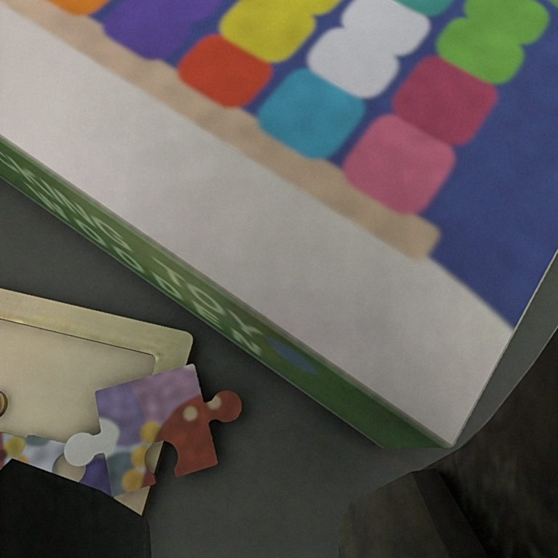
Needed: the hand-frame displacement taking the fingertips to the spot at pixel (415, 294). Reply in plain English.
From the current fingertip position, the spot at pixel (415, 294) is reached by moving 0.036 metres to the right, 0.037 metres up and 0.019 metres forward.
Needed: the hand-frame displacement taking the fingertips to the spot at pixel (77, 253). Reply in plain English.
From the current fingertip position, the spot at pixel (77, 253) is reached by moving 0.062 metres to the left, 0.037 metres up and 0.082 metres forward.
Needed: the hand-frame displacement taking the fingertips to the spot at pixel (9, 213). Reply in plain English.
From the current fingertip position, the spot at pixel (9, 213) is reached by moving 0.087 metres to the left, 0.050 metres up and 0.089 metres forward.
